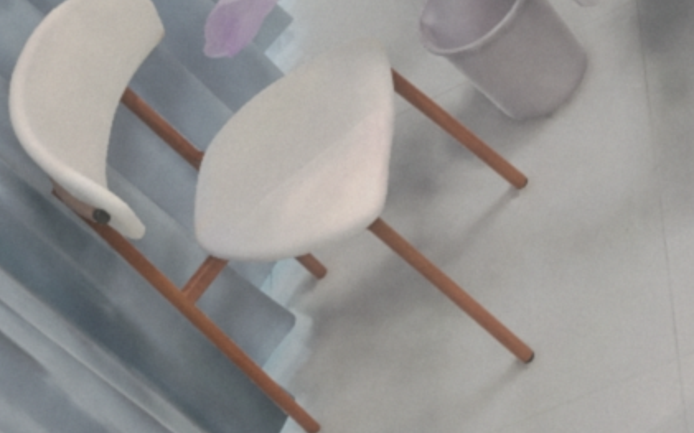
What's the range from the camera to the white chair at (277, 183), in feet? Reply in plain English. -> About 12.0 feet.
how far away is the surface at (531, 369) from the camera in this shot
Report lengths in feet. Reply in plain English. -> The surface at (531, 369) sits about 12.3 feet away.
Distance of the surface at (216, 130) from the lens, in feet? Reply in plain English. -> The surface at (216, 130) sits about 14.0 feet away.
Next, the distance between the white chair at (277, 183) and the surface at (633, 313). Report lengths in feet. Reply in plain English. -> Roughly 2.0 feet.
At what distance from the camera does the surface at (422, 211) appear, in feet? Reply in plain English. -> 13.6 feet.
Tell me if the surface at (389, 32) is farther away than the surface at (686, 308). Yes or no? -> Yes.
How far away from the viewer does the surface at (358, 389) sit, in feet? Reply in plain English. -> That's 13.0 feet.
i need the depth for the surface at (633, 313)
Report lengths in feet. Reply in plain English. -> Roughly 12.1 feet.
